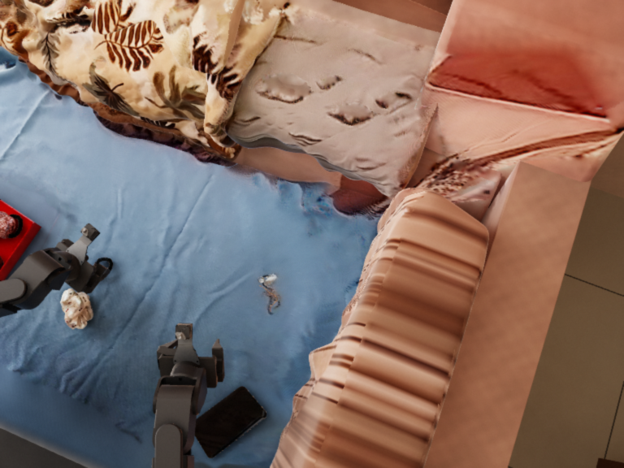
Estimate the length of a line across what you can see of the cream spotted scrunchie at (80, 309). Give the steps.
Actual size ≈ 6.0 cm
Edge pixels: (63, 311), (90, 304)
Size in the image = √((90 - 63)² + (311 - 304)²) = 28 px
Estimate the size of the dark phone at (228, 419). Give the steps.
Actual size ≈ 14.7 cm
Edge pixels: (199, 442), (255, 399)
Size in the image = √((255 - 199)² + (442 - 399)²) = 71 px
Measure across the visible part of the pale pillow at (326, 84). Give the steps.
Actual size ≈ 37.2 cm
Edge pixels: (255, 59), (432, 121)
Size in the image = √((432 - 255)² + (121 - 59)²) = 188 px
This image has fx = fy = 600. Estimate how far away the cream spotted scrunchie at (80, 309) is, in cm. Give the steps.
Distance from the camera = focal length × actual size / size in the image = 600 × 6.0 / 28 = 128.6 cm
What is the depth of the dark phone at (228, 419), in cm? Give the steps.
Distance from the camera = focal length × actual size / size in the image = 600 × 14.7 / 71 = 124.2 cm
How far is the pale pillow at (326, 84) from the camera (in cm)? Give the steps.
Distance from the camera = focal length × actual size / size in the image = 600 × 37.2 / 188 = 118.7 cm
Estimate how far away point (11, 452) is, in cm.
148.5
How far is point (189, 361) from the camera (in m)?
1.070
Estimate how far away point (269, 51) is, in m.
1.179
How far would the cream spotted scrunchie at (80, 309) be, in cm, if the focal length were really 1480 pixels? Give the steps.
Distance from the camera = focal length × actual size / size in the image = 1480 × 6.0 / 28 = 317.1 cm
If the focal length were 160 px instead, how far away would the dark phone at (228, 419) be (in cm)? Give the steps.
Distance from the camera = focal length × actual size / size in the image = 160 × 14.7 / 71 = 33.1 cm
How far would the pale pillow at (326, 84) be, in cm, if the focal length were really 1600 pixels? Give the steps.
Distance from the camera = focal length × actual size / size in the image = 1600 × 37.2 / 188 = 316.6 cm
